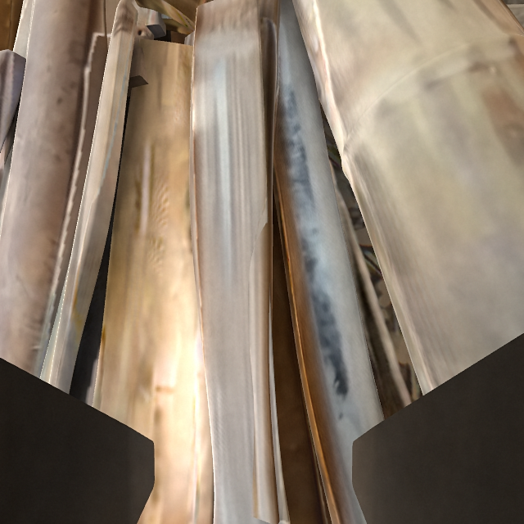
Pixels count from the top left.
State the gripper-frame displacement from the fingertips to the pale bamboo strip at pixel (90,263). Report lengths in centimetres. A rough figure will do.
left by 8, then up by 5, then forward by 6

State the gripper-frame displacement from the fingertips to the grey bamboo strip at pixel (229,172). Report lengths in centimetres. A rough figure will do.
left by 1, then up by 9, then forward by 8

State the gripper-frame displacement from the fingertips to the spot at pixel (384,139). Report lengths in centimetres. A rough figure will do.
right by 5, then up by 10, then forward by 5

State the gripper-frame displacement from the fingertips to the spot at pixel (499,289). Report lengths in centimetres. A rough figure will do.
right by 8, then up by 4, then forward by 2

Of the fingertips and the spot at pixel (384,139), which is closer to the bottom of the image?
the fingertips

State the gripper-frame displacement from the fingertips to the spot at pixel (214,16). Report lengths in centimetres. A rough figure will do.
left by 2, then up by 18, then forward by 9

